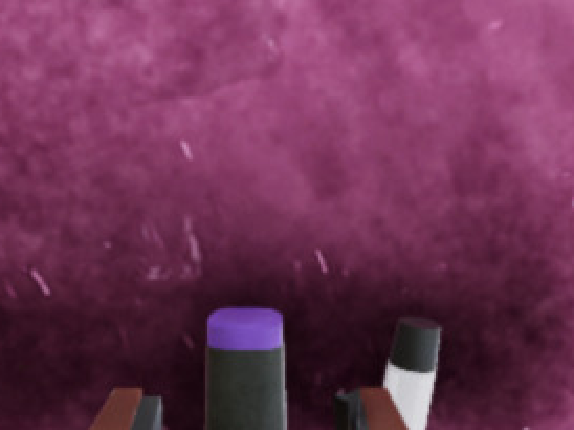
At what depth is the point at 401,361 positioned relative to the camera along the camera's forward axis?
18.8cm

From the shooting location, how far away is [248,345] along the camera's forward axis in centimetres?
18.1

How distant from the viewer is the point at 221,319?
0.18 meters

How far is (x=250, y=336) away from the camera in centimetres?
18.1

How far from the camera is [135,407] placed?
0.15 metres

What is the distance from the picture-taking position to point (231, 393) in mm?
183
